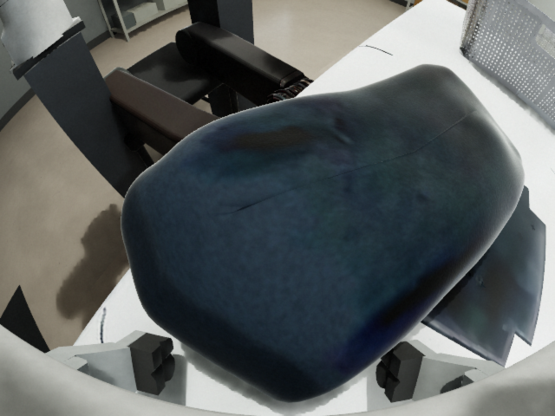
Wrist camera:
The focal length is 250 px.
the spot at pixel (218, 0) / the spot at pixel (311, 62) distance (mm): 1093
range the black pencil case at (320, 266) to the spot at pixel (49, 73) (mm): 575
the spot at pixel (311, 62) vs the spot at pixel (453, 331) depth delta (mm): 1349
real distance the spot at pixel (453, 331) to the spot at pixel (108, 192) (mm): 1268
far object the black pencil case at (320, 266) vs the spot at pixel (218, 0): spot at pixel (218, 0)
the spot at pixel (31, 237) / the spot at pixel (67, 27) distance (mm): 1204
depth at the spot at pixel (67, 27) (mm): 270
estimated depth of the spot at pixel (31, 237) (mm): 873
